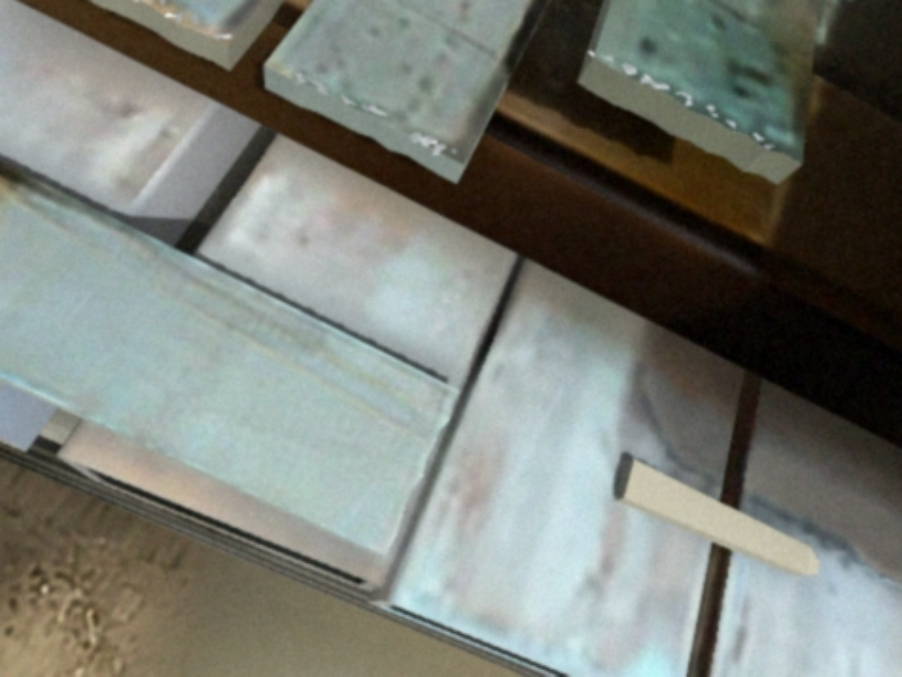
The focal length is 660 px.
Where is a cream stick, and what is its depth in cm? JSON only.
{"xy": [781, 555], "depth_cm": 16.3}
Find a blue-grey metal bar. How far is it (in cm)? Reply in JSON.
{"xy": [67, 301], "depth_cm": 13.6}
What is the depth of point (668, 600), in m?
0.156
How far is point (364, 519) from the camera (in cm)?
13.7
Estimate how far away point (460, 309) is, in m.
0.169
